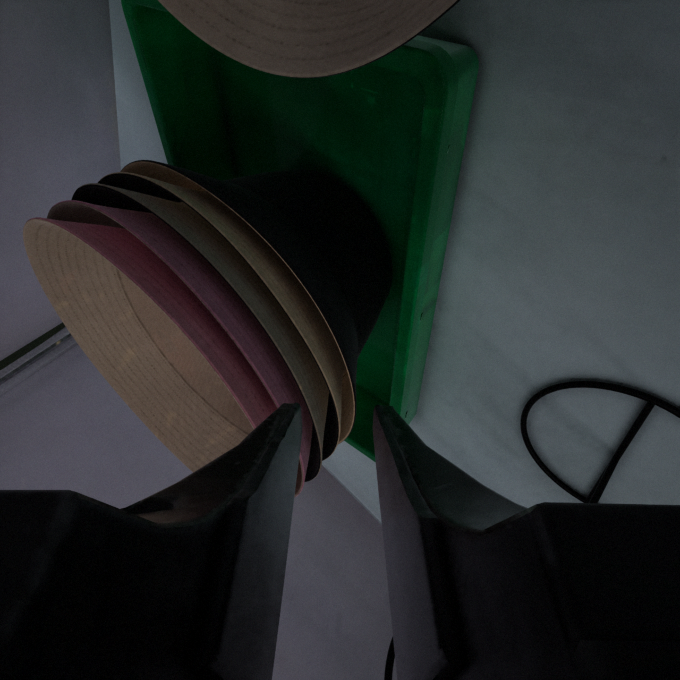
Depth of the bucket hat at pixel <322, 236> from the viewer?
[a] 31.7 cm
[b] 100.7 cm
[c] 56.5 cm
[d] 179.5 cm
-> a
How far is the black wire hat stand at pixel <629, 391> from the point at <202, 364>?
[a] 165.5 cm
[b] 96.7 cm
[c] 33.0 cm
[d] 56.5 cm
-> c
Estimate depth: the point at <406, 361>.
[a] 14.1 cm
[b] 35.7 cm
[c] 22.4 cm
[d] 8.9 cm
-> b
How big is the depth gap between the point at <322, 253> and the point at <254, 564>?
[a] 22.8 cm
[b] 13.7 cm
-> a
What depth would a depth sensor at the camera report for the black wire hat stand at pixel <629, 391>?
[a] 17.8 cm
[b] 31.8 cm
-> b
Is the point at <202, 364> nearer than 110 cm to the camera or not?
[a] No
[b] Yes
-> b
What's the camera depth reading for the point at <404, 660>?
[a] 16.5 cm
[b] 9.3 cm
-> b
